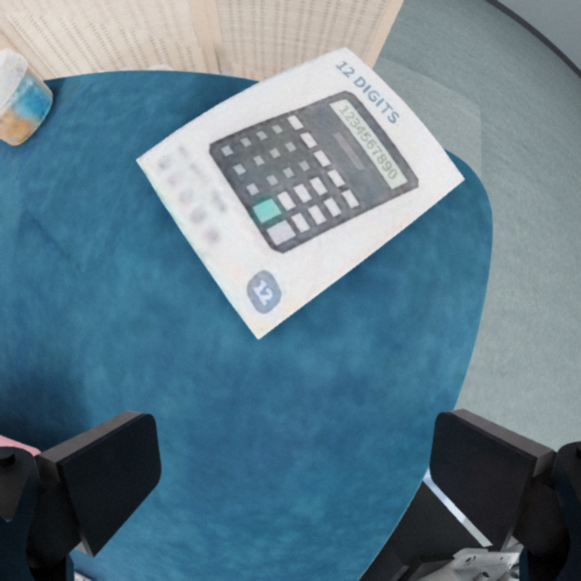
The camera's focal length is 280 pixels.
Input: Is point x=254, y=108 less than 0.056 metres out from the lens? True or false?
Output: False.
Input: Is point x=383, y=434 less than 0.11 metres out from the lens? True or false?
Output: False.
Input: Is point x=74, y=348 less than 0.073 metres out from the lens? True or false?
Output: False.
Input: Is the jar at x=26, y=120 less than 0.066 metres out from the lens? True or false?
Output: False.
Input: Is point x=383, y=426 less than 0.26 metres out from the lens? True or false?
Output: True.
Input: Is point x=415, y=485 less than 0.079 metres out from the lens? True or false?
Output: False.
